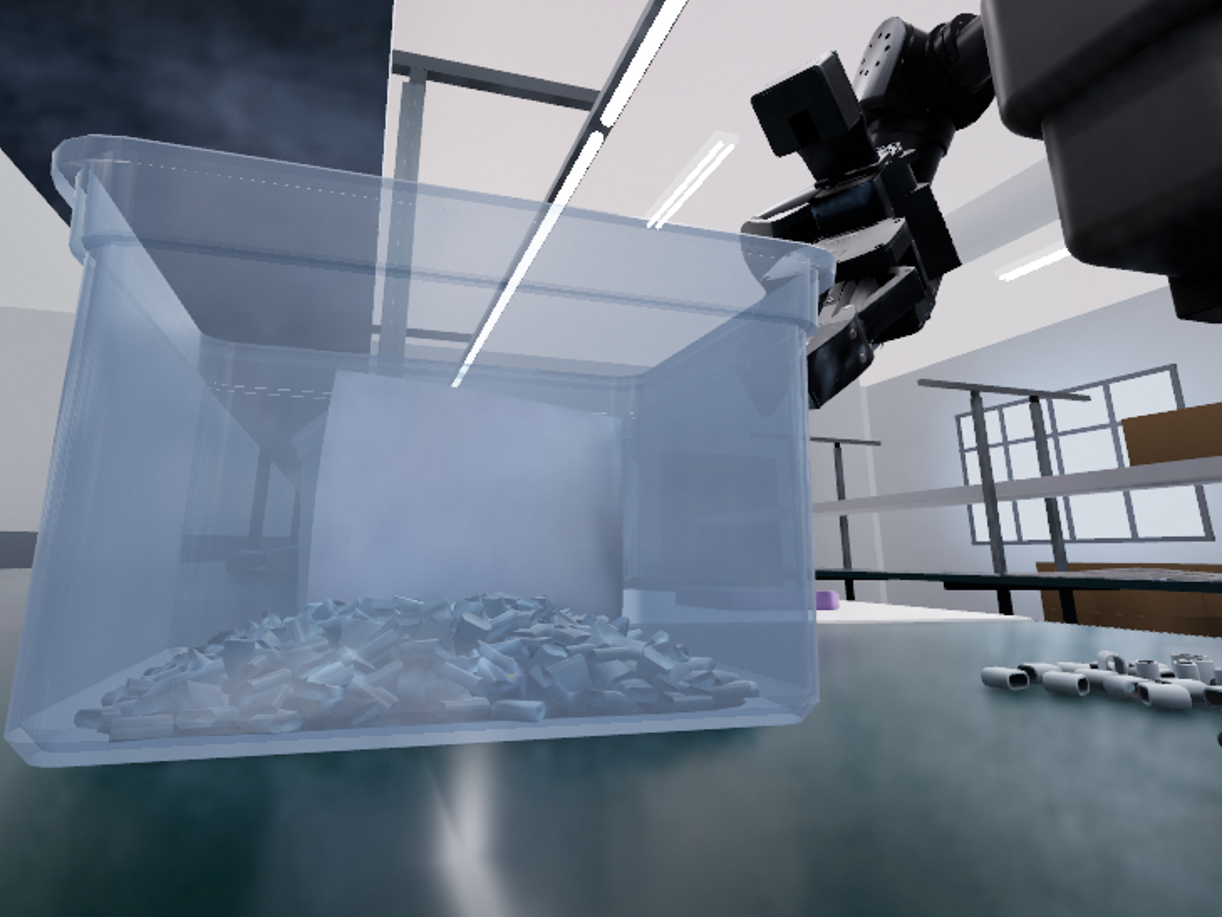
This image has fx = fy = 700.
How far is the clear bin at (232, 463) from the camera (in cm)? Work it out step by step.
Actual size ≈ 17.4 cm
Opposite edges: (51, 449), (812, 512)
Size in pixels = √((812 − 51)² + (512 − 449)²) = 764 px
Depth = focal length × actual size ÷ size in pixels = 700 × 17.4 ÷ 764 = 15.9 cm
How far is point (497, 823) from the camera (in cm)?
10.9
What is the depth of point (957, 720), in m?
0.186
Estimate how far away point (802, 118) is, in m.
0.439
